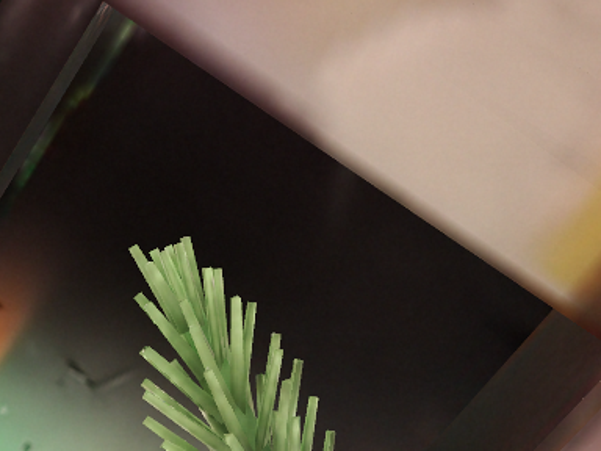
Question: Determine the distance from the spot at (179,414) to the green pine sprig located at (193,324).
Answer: About 1.0 centimeters, straight-line.

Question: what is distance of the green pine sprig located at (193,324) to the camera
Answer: About 10.5 centimeters.

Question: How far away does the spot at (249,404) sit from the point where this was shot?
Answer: Roughly 11.2 centimeters from the viewpoint.

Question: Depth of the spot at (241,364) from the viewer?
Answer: About 10.6 centimeters.

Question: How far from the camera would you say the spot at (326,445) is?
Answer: The spot at (326,445) sits about 11.0 centimeters away.

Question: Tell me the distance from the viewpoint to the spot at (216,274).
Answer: Estimated at 10.9 centimeters.

